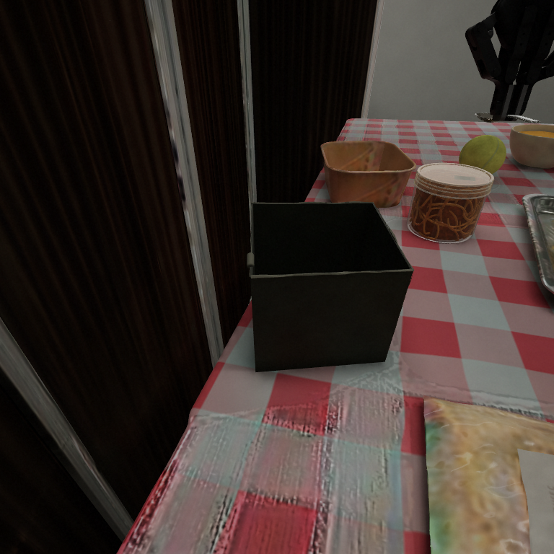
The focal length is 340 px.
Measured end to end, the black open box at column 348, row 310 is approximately 13.4 cm.
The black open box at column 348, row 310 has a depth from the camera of 21.4 cm.
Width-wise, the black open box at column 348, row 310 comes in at 9.6 cm.
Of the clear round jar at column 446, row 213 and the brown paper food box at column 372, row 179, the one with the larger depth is the brown paper food box.
